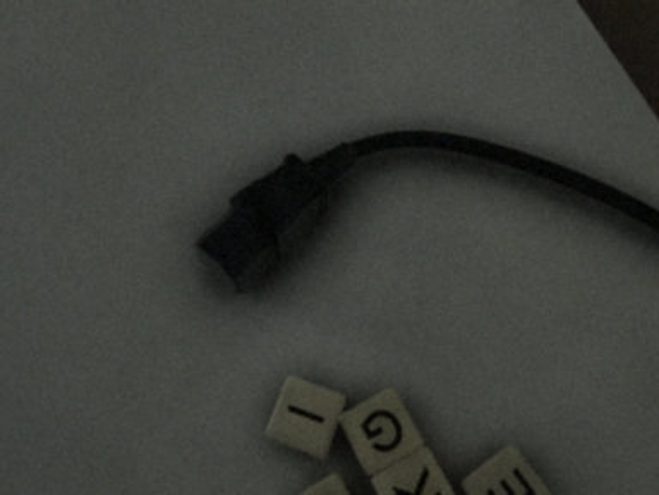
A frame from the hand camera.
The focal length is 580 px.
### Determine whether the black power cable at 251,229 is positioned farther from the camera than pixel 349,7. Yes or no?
No

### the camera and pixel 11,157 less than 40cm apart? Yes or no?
Yes

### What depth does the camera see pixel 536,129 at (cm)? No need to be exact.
21

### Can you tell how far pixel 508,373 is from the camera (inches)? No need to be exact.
7

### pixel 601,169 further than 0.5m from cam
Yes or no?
No

